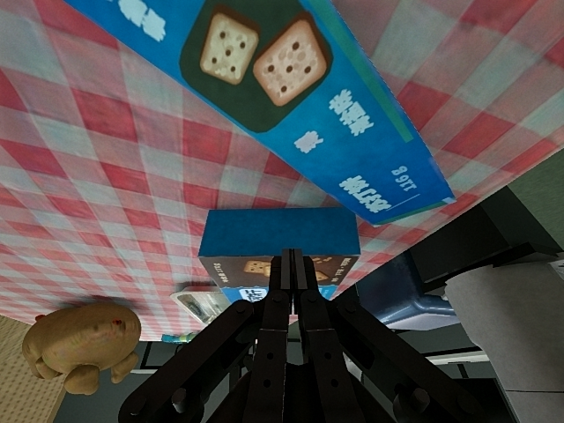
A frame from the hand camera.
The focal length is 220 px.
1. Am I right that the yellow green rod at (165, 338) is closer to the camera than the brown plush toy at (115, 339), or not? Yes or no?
no
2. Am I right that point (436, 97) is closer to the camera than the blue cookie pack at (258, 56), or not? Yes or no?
no
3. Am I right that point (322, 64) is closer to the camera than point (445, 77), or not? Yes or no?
yes
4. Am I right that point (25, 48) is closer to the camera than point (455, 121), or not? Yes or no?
yes
